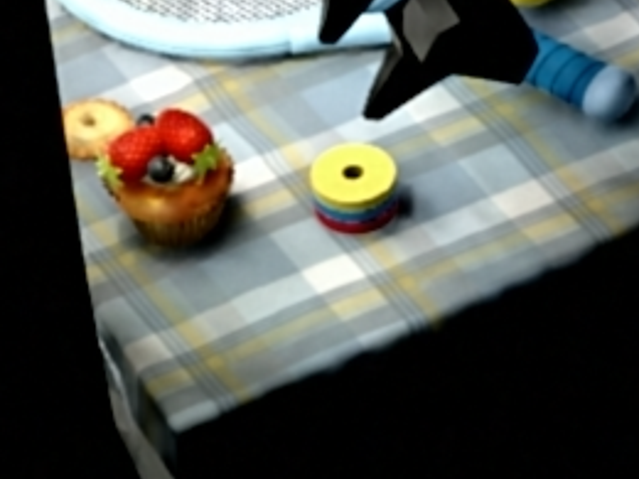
Q1. Roughly how far is point column 465, row 416 from the strawberry cupcake located at column 168, row 185 in the actual scene in m? Leave out the unit.
A1. 0.20

Q2. Find the distance between point column 298, row 92 and the camera. Report lengths in m. Leave out the unit.
A2. 2.20

Q3. How far away does the strawberry cupcake located at column 168, row 185 sit from the point where this was shot in m? Leave out the unit.
A3. 2.08

Q4. Could you estimate how far the yellow disc located at column 330, row 195 is from the camera in m? Leave out the unit.
A4. 2.10

Q5. How far apart are point column 308, row 70 and the yellow disc located at column 330, row 195 in real space, point to point in m? Leave out the unit.
A5. 0.13

Q6. I want to know how far point column 106, row 303 is from the camera. Report lengths in m. Leave out the unit.
A6. 2.09

Q7. From where this photo was taken, how far away is point column 465, row 416 in m? Leave out the unit.
A7. 2.12

